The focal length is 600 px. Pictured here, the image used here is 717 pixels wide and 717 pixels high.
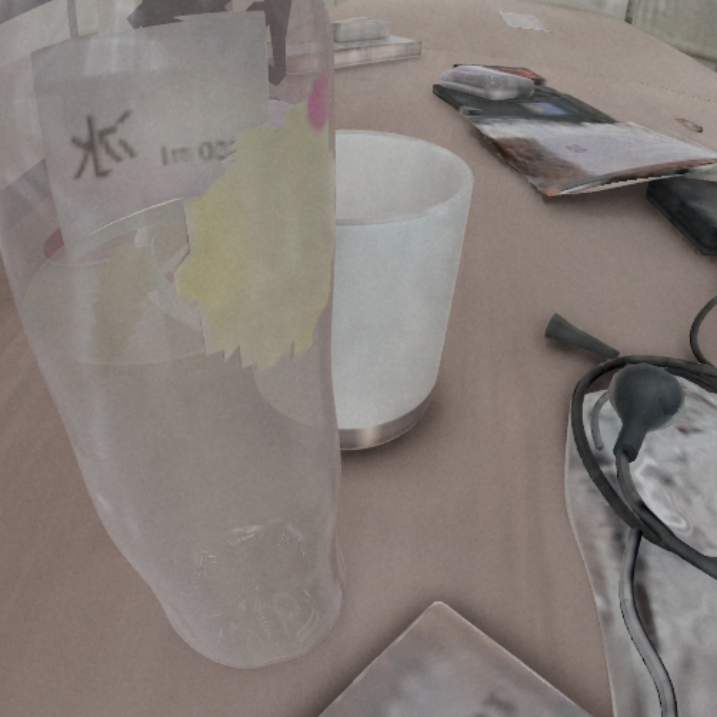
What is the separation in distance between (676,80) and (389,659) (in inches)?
47.27

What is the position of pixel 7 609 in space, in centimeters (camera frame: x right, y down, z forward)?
(-13.6, 9.0, 18.7)

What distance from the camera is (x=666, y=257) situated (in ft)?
1.274

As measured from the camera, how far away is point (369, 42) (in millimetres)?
844

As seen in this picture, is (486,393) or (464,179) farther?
(486,393)

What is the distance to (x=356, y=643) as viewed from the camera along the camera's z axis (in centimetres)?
18.3

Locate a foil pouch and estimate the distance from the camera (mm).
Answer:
(546,156), 507 mm

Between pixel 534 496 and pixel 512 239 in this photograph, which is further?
pixel 512 239

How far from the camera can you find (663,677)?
15.6 cm

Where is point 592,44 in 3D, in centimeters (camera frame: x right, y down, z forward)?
(52.4, -75.2, 121.0)

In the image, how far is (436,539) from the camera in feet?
0.704

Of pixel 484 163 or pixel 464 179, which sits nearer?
pixel 464 179

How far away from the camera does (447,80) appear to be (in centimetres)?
67.4

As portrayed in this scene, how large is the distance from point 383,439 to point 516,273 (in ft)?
0.555

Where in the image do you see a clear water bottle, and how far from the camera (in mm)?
(112, 254), 77 mm

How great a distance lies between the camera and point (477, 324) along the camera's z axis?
1.045ft

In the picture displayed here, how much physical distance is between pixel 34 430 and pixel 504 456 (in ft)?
0.716

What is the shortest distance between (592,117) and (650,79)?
484mm

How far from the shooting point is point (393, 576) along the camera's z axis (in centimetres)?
20.3
